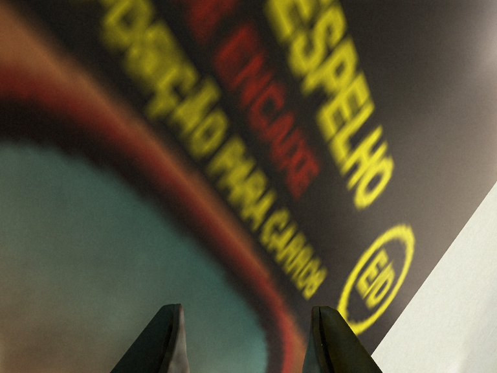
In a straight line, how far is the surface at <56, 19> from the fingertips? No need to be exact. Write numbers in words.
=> Six centimetres.
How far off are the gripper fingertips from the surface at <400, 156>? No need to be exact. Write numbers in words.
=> Eight centimetres.
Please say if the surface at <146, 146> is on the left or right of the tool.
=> Left.
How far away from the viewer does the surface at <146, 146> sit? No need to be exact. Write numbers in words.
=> Ten centimetres.
